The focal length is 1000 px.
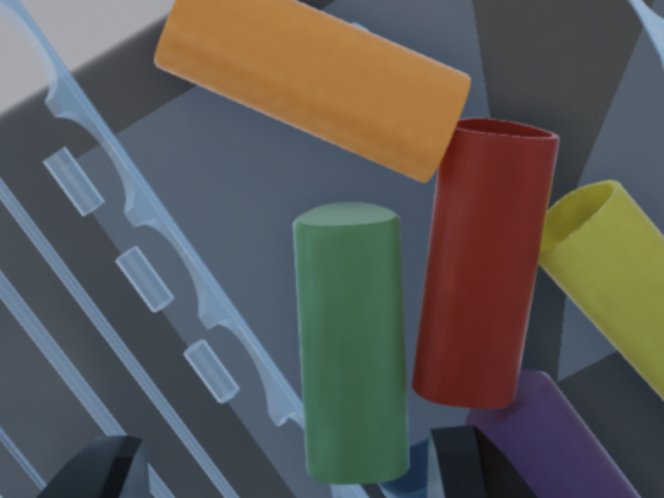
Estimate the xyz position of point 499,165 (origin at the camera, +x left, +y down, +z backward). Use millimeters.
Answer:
(-18, -9, -109)

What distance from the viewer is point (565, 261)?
113 millimetres

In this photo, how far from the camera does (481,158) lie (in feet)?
0.356

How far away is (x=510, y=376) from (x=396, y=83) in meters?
0.037

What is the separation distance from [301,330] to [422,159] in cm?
2.5

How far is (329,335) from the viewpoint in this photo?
4.55 inches

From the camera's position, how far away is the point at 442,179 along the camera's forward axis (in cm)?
11.2

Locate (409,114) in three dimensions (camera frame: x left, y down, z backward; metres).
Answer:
(-0.008, -0.014, -0.107)

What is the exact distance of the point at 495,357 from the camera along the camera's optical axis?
0.115 metres

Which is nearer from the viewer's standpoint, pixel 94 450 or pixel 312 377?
pixel 94 450

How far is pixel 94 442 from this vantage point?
91mm

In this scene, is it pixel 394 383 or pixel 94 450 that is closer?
pixel 94 450

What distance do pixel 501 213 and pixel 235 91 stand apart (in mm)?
32

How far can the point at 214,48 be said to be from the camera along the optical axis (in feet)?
0.342

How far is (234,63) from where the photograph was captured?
10.5 cm

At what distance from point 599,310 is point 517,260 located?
0.012 meters
